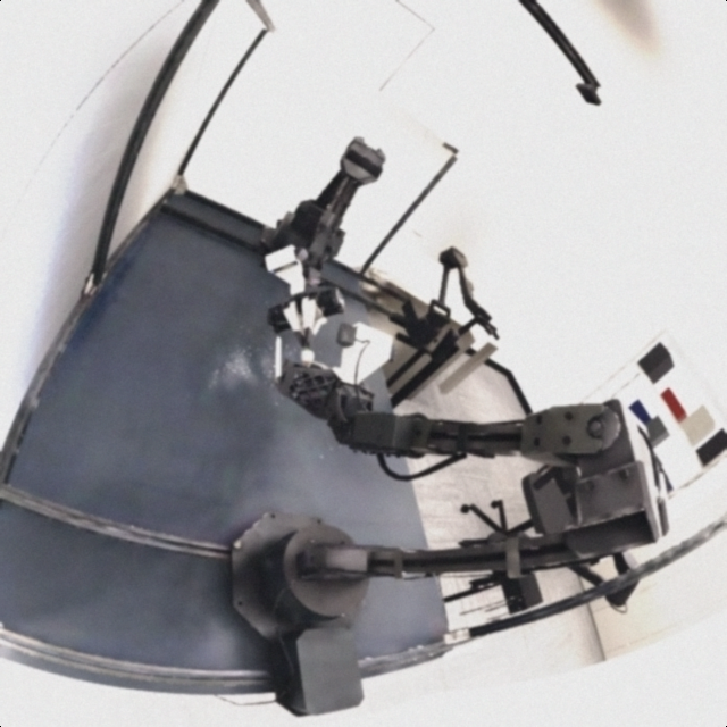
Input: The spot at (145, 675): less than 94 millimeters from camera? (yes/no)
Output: no
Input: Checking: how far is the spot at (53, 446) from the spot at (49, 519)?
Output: 106 millimeters
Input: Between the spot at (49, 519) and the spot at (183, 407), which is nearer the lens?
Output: the spot at (49, 519)
